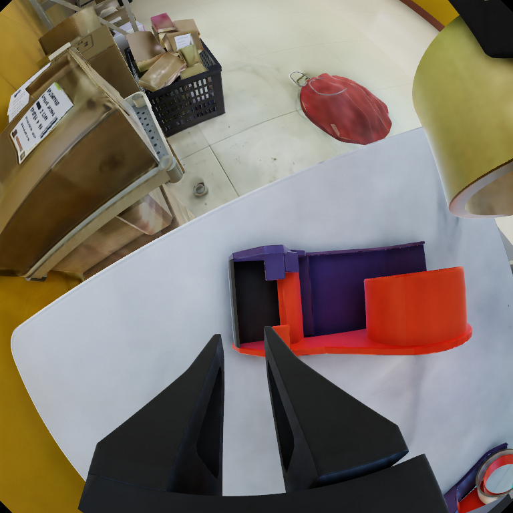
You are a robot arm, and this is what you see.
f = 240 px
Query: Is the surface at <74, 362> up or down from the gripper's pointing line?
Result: down
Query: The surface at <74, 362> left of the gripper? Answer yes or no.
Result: yes
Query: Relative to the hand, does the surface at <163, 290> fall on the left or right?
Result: left
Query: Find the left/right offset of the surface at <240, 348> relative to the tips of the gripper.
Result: left by 0.1 in
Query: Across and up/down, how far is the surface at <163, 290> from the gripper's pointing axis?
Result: left by 2.5 in / down by 0.8 in
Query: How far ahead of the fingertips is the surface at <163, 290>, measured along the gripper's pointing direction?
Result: 3.0 in
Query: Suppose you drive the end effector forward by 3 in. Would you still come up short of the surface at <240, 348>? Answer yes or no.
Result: no
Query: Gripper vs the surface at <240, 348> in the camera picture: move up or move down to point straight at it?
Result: down
